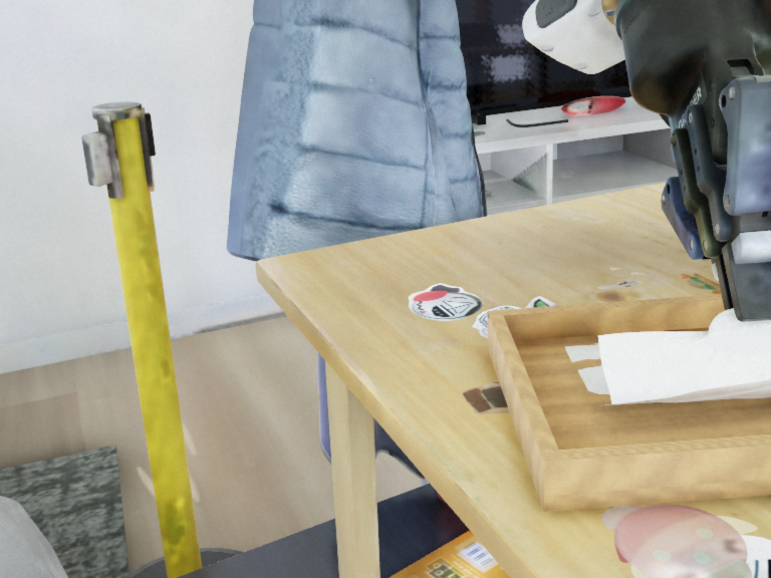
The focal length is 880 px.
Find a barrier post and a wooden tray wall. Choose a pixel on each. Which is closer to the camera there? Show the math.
Barrier post: pixel (120, 143), depth ~ 129.5 cm
Wooden tray wall: pixel (619, 459), depth ~ 36.8 cm
Depths: 36.8 < 129.5
Answer: wooden tray wall
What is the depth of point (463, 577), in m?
1.12
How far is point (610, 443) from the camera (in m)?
0.41
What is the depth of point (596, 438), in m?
0.41
